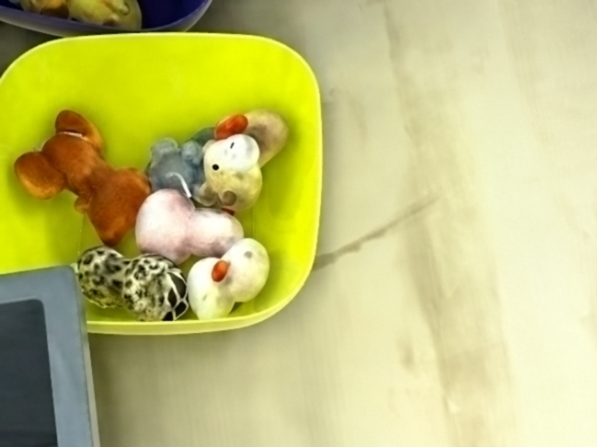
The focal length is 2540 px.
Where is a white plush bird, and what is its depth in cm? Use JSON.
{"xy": [209, 280], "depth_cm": 146.8}
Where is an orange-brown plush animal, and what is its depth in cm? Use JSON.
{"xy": [72, 147], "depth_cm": 149.9}
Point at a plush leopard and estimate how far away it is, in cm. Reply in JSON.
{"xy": [161, 299], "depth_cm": 146.6}
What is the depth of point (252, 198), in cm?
149.7
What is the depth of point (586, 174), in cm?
154.5
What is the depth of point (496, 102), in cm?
157.2
